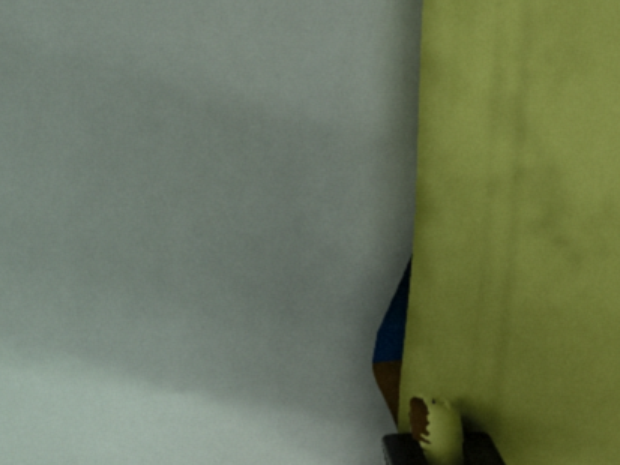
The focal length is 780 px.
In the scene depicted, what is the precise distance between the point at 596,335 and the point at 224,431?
8.3 centimetres

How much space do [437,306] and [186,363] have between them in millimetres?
56

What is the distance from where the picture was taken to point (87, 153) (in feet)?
0.539

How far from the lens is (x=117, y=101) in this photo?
0.535ft

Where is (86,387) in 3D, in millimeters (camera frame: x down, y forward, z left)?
(35, 172, 50)

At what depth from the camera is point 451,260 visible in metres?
0.159

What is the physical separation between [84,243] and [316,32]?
0.217 feet

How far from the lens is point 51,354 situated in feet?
0.560

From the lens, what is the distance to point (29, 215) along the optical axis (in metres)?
0.166

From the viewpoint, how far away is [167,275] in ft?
0.553

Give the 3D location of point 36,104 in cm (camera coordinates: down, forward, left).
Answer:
(-2.7, 16.3, 5.7)

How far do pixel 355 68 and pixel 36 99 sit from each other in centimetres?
6.6

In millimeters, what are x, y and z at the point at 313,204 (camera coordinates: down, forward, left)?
(-6, 167, -1)

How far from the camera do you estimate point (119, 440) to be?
0.174 metres

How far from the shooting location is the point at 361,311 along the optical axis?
0.560 feet

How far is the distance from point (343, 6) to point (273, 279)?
0.192 feet

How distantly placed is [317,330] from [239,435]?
0.030 metres

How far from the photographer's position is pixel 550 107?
154 mm
